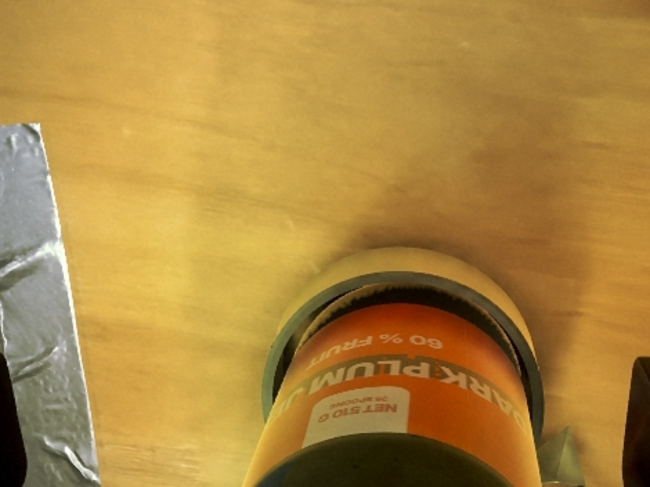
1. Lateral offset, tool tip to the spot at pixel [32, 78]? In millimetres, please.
Left: 96 millimetres
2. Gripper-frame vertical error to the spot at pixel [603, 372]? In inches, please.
Down: 3.1 inches
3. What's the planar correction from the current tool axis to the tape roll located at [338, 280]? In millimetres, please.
Left: 7 millimetres, then down: 41 millimetres
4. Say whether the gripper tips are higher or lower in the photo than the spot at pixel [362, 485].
Higher
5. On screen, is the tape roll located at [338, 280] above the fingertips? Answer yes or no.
Yes
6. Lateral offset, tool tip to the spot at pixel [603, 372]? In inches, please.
Right: 2.9 inches
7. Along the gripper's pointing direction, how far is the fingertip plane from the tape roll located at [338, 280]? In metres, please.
About 0.105 metres
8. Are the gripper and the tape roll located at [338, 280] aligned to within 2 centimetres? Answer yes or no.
No
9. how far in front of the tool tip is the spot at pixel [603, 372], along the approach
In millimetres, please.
About 117 millimetres
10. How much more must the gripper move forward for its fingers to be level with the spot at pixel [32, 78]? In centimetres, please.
About 13.5 centimetres
